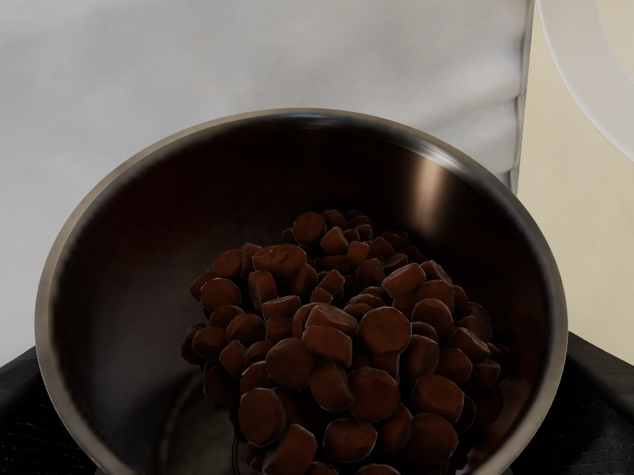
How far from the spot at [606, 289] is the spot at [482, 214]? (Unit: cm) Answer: 44.1 centimetres
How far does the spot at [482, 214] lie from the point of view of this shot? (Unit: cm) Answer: 11.4 centimetres from the camera.
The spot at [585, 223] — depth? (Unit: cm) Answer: The depth is 48.1 centimetres.
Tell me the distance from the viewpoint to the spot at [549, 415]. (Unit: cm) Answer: Roughly 9.9 centimetres from the viewpoint.
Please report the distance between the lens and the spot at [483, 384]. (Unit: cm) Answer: Approximately 9.6 centimetres.
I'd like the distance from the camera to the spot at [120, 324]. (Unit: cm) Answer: 12.2 centimetres or so.
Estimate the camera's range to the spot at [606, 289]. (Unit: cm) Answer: That's 49.9 centimetres.
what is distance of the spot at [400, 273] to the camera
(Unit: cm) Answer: 10.5 centimetres.
